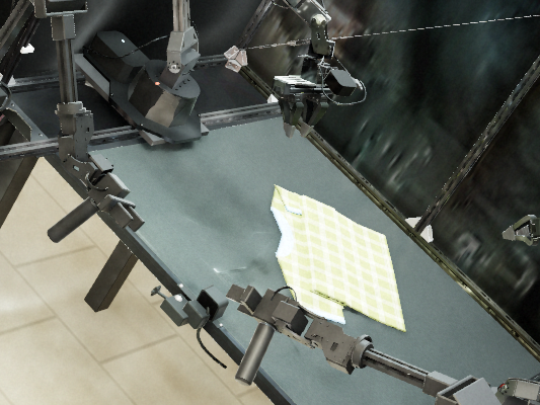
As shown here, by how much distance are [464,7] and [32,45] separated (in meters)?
0.898

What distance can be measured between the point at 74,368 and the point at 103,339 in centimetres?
15.8

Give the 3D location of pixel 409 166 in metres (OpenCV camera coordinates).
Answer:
(0.305, -0.078, 2.977)

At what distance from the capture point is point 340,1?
3.014m

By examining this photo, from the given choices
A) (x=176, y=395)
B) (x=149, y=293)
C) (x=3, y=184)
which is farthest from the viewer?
(x=149, y=293)

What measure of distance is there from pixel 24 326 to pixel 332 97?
3.086 feet

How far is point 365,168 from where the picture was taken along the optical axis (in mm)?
3044

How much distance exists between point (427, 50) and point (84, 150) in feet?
3.195

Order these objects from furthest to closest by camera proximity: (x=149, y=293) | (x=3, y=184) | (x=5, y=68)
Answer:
1. (x=149, y=293)
2. (x=3, y=184)
3. (x=5, y=68)

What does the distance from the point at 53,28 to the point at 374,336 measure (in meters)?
0.866

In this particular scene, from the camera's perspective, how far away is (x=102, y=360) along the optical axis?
11.026ft

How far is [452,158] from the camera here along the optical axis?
2.915m

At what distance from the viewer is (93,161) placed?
2179mm

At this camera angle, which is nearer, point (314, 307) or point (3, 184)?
point (314, 307)

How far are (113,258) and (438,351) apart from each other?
1055mm

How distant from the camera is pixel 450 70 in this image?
2887 millimetres

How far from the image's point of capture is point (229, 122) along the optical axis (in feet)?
9.712

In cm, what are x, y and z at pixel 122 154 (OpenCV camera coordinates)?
(-28.4, -9.2, 263.2)

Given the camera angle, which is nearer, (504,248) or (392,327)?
(392,327)

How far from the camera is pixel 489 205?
9.452 ft

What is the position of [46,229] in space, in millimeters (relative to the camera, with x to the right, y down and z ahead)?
(-597, 72, 3658)

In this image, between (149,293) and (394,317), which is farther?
(149,293)

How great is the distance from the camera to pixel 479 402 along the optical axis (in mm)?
1851
